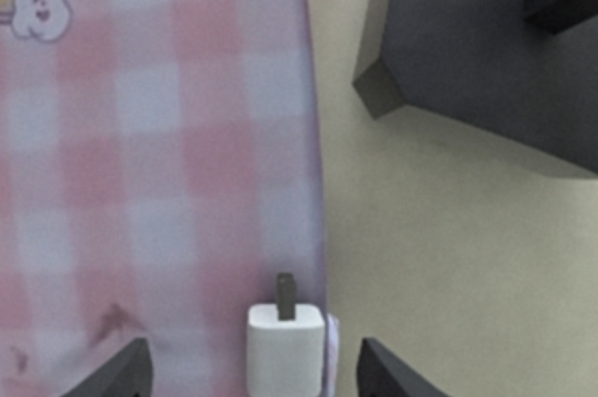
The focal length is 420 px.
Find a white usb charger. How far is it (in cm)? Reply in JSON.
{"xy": [285, 371], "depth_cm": 13.1}
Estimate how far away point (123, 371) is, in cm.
8.2
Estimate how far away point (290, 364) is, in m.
0.131
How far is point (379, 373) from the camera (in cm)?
8.4
